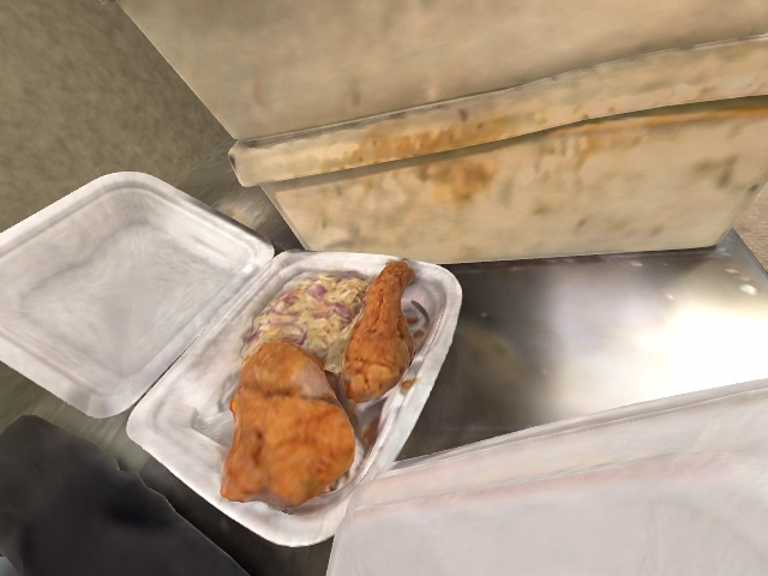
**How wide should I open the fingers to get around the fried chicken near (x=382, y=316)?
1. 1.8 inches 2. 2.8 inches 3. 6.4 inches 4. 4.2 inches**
1

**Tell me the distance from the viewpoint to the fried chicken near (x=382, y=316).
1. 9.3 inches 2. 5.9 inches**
1

